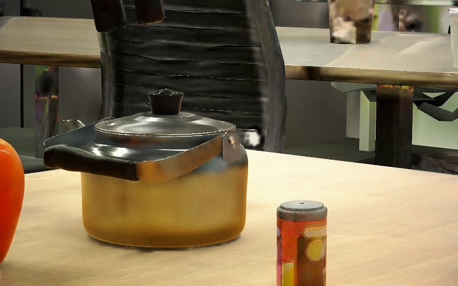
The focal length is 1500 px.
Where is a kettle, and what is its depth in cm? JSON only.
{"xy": [163, 178], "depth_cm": 93.9}
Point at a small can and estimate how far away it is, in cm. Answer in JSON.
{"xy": [308, 267], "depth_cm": 81.5}
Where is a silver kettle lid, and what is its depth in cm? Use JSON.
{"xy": [157, 121], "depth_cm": 99.2}
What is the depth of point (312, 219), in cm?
81.2
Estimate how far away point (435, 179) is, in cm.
128.9
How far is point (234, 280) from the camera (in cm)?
88.8
